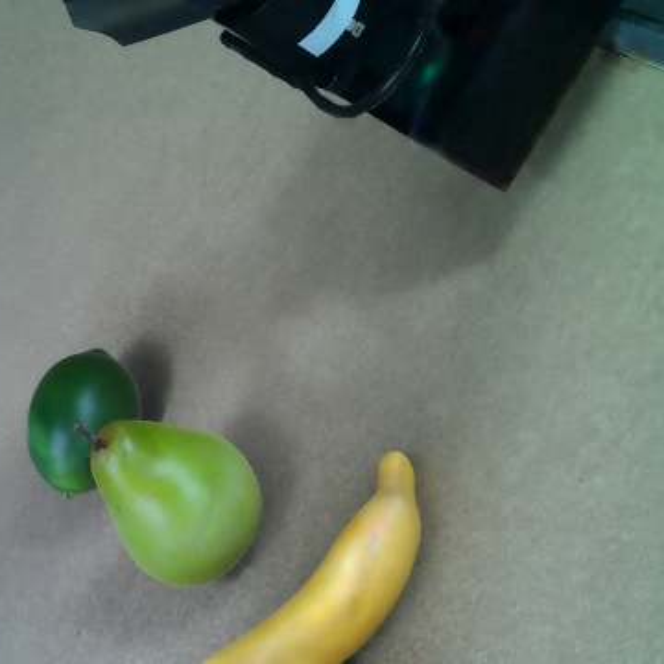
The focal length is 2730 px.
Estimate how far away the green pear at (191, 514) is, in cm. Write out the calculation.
Real span ≈ 8.3 cm
Endpoints: (149, 420), (219, 576)
Apparent span = sqrt((219 - 149)^2 + (576 - 420)^2) = 171 px
Distance = focal length * real span / apparent span = 2730 * 8.3 / 171 = 132.5 cm
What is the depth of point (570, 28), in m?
1.25
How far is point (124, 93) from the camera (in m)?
1.61
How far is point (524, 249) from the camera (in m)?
1.28
